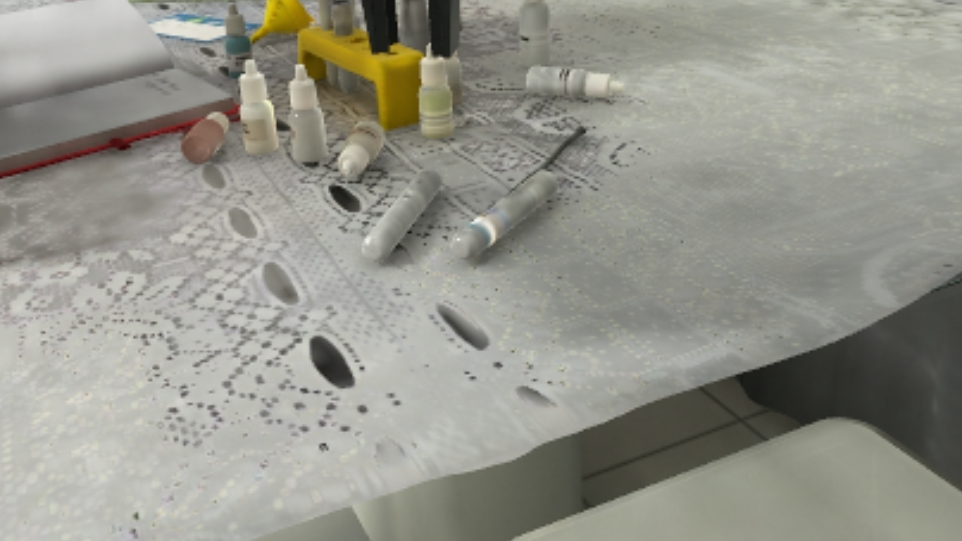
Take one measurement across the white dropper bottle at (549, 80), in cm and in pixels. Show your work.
Physical size ≈ 4.7 cm
Endpoints: (526, 78), (585, 84)
Apparent size = √((585 − 526)² + (84 − 78)²) = 59 px
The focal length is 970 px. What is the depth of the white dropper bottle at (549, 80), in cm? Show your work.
Depth = focal length × physical size ÷ apparent size = 970 × 4.7 ÷ 59 = 77.3 cm
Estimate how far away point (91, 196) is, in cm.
64.9
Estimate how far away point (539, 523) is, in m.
1.12
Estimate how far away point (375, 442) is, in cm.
38.9
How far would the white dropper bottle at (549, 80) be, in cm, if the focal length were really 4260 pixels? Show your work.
Depth = focal length × physical size ÷ apparent size = 4260 × 4.7 ÷ 59 = 339.4 cm
